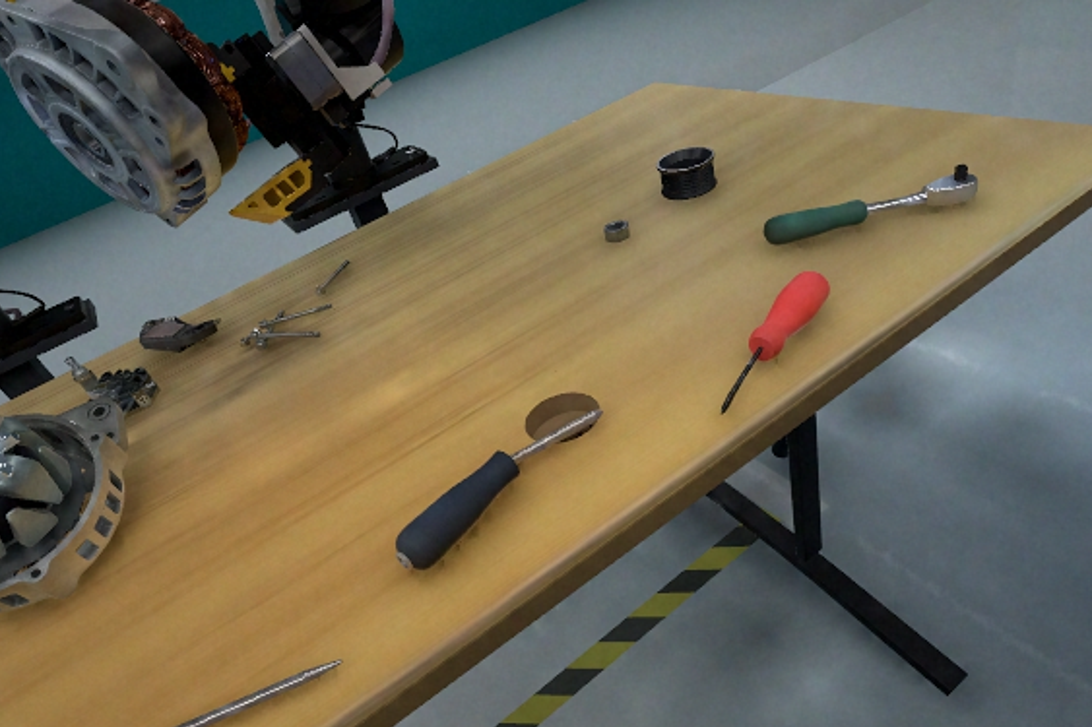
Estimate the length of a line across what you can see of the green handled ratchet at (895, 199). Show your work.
True size ≈ 16.0 cm
Edge pixels: (764, 232), (977, 179)
Size in the image = √((977 - 764)² + (232 - 179)²) = 219 px
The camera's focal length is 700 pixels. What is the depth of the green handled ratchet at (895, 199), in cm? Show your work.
Distance from the camera = focal length · true size / size in the image = 700 · 16.0 / 219 = 51.1 cm
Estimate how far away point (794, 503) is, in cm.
105.8
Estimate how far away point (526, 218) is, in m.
0.743
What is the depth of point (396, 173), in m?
0.924
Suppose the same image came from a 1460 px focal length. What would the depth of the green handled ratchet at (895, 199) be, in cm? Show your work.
Distance from the camera = focal length · true size / size in the image = 1460 · 16.0 / 219 = 106.7 cm
